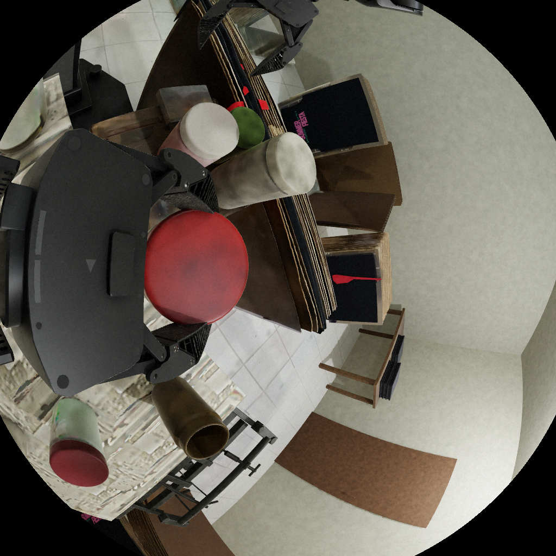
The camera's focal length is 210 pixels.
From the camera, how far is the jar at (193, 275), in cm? 15.4
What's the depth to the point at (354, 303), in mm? 1440
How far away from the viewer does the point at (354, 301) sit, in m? 1.435
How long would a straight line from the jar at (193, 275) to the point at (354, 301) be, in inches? 56.1
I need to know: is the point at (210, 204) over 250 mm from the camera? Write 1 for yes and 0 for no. 0
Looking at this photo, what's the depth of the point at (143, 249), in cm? 7.1
